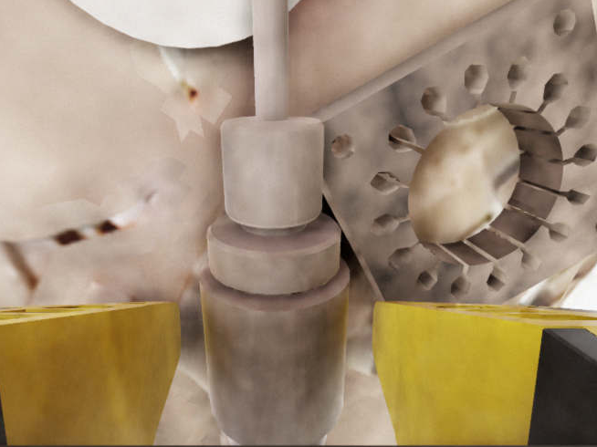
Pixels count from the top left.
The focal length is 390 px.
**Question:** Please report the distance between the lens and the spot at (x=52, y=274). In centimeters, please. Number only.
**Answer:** 9.7

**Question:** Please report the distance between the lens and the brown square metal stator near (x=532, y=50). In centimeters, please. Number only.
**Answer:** 8.7

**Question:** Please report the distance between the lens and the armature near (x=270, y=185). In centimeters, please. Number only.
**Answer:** 7.5

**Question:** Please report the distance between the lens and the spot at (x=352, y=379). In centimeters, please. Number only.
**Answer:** 12.1

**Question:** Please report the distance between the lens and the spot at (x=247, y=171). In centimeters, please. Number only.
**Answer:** 7.5

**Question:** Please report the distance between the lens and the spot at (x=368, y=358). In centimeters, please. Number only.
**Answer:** 12.1

